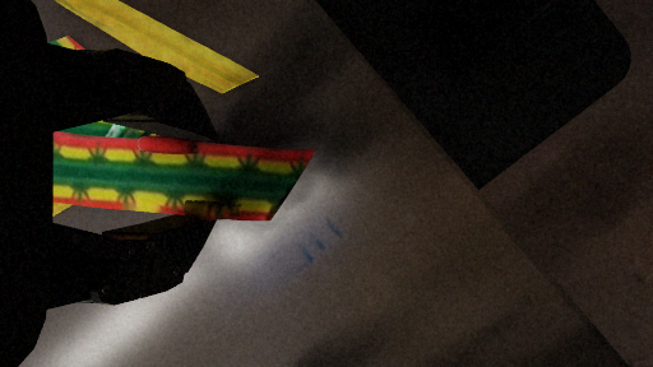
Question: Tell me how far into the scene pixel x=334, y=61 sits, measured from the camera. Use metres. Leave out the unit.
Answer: 0.242

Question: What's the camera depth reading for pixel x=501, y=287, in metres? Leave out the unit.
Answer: 0.240

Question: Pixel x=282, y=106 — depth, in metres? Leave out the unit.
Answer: 0.244

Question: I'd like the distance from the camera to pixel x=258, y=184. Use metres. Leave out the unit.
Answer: 0.193

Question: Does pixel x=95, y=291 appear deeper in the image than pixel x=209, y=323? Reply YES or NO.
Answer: NO

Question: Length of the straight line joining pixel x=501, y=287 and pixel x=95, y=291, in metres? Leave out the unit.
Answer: 0.259

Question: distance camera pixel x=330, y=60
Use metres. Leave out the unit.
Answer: 0.242

